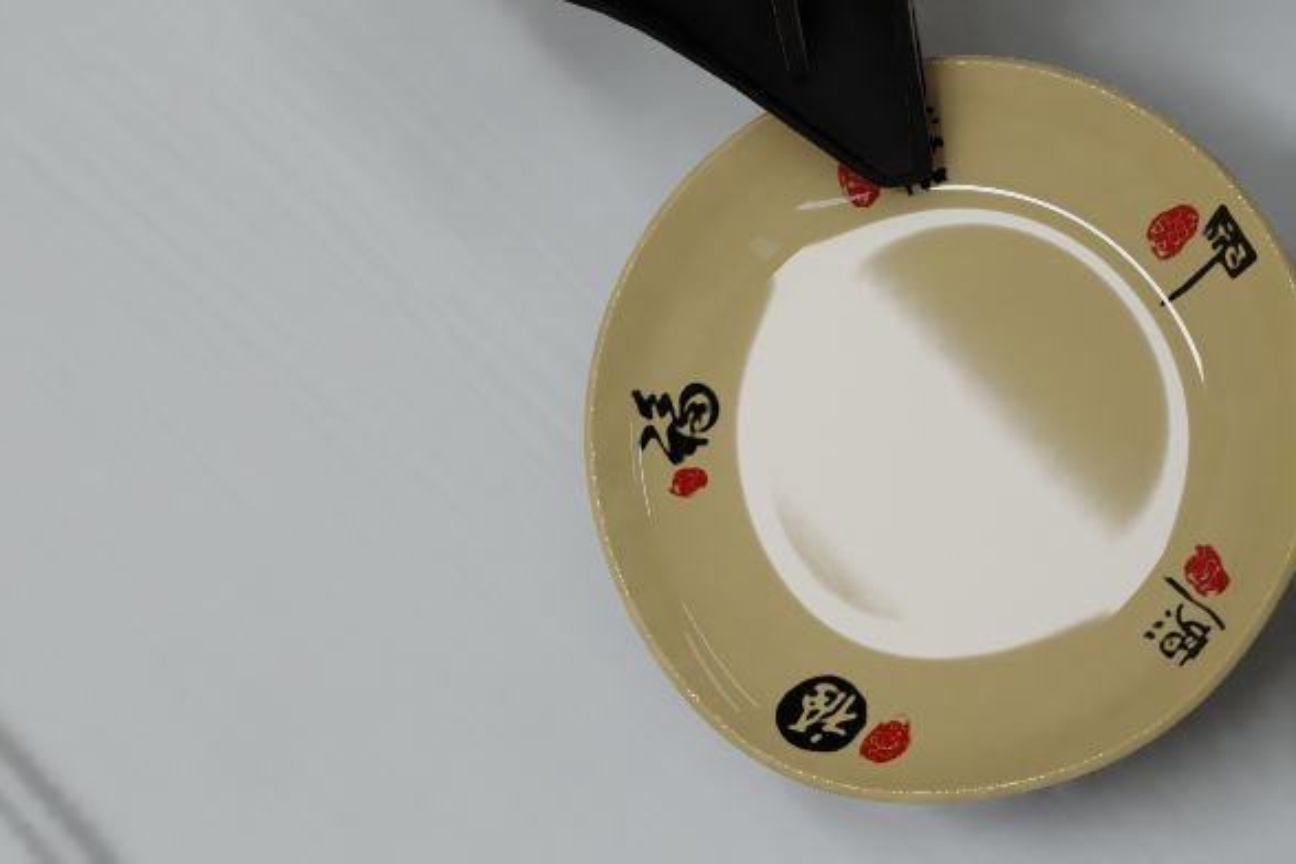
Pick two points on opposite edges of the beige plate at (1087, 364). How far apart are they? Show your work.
Physical size ~ 15.7 cm
Edges: (940, 55), (940, 804)
Apparent size = 804 - 55 = 749 px
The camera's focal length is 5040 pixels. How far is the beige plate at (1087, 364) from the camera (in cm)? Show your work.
Depth = focal length * physical size / apparent size = 5040 * 15.7 / 749 = 105.6 cm
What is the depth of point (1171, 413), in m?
1.049
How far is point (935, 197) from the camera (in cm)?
107.1
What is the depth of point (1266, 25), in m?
1.137
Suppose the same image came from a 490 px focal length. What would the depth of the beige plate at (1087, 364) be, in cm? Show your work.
Depth = focal length * physical size / apparent size = 490 * 15.7 / 749 = 10.3 cm
